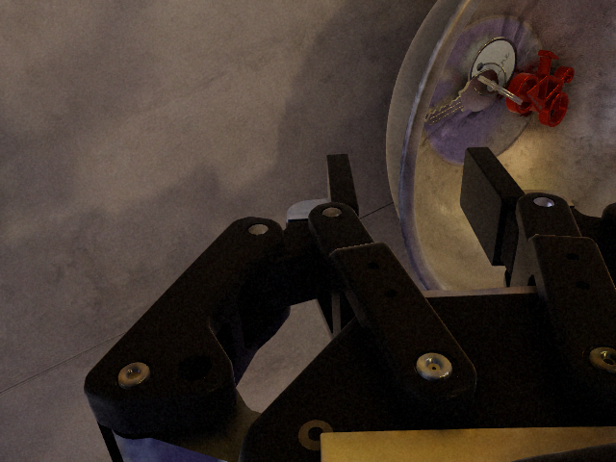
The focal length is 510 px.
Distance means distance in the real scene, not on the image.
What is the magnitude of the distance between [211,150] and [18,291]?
0.107m

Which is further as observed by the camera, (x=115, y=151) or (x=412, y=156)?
(x=115, y=151)

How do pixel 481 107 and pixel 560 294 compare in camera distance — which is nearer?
pixel 560 294

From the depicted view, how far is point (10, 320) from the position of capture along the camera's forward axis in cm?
23.3

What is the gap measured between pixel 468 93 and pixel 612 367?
22.0 cm

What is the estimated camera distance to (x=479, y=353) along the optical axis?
0.086 meters

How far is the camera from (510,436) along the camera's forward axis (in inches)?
2.74

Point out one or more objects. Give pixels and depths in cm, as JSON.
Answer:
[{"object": "keys", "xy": [545, 98], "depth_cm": 27.3}]

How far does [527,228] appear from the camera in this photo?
0.114 metres

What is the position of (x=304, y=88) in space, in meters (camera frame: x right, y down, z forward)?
(-0.002, -0.067, 0.238)

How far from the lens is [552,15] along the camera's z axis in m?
0.267

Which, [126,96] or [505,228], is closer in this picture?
[505,228]

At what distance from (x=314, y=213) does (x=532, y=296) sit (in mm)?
53

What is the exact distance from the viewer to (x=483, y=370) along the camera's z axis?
0.083 m

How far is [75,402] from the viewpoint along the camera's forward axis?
267mm

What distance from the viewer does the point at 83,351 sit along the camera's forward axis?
10.05 inches

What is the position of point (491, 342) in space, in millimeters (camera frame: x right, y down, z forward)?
(32, 19, 88)
